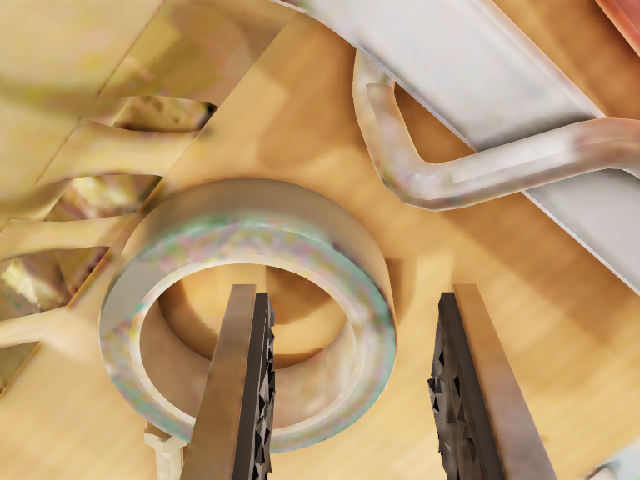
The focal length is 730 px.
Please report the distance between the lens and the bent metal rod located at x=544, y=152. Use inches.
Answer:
The depth is 3.4 inches.
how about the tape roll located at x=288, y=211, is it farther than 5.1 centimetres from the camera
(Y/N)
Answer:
Y
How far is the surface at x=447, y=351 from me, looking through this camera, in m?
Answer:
0.111 metres from the camera.
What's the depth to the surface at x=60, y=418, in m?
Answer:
0.155 metres.
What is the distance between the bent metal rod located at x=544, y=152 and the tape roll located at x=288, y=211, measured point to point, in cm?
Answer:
That's roughly 4.4 centimetres.
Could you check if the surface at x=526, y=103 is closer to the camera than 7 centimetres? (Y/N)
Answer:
N
